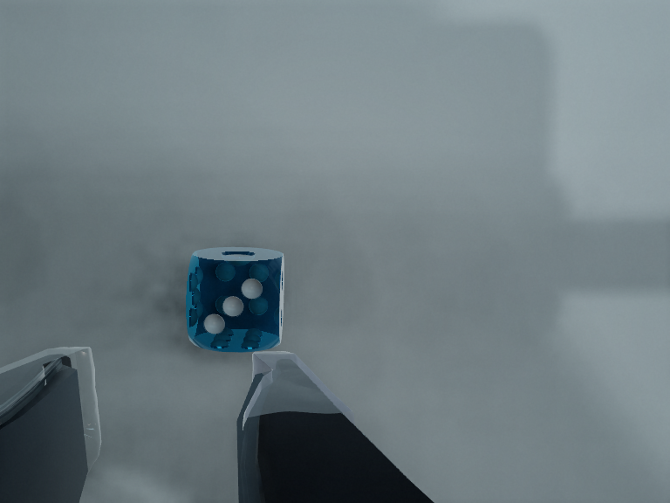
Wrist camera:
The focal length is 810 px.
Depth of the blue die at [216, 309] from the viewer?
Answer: About 10.2 cm.
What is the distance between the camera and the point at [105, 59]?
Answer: About 10.9 cm.
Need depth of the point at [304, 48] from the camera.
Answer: About 11.0 cm.
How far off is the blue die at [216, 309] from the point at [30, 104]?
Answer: About 3.9 cm.
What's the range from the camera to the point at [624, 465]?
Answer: About 11.9 cm.
